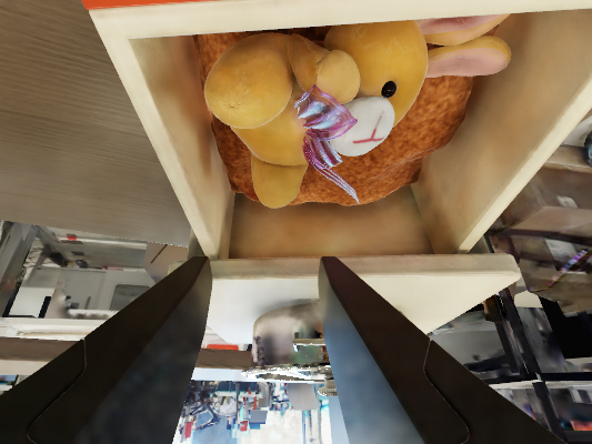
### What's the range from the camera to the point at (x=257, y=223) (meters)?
around 0.171m

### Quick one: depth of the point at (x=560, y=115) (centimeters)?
around 8.6cm

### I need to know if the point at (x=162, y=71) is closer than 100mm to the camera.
yes

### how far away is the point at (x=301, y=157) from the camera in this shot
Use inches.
around 3.9in

